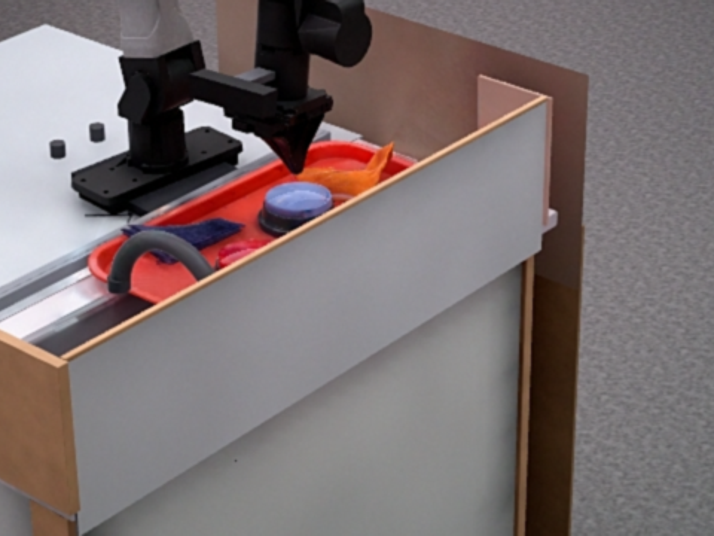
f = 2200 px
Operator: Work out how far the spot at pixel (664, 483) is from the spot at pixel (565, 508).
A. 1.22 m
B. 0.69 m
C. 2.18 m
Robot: B
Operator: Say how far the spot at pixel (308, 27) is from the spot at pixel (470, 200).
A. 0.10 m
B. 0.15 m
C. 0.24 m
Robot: C
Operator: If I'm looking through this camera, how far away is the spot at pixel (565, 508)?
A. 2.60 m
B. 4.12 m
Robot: A
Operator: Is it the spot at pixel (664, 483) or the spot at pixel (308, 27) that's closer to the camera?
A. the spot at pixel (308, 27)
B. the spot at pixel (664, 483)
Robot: A
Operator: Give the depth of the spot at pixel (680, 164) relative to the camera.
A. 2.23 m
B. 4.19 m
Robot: B
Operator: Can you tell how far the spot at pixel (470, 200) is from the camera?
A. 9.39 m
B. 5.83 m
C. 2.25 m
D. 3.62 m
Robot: C
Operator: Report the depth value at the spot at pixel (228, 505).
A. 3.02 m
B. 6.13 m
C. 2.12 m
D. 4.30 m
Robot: C
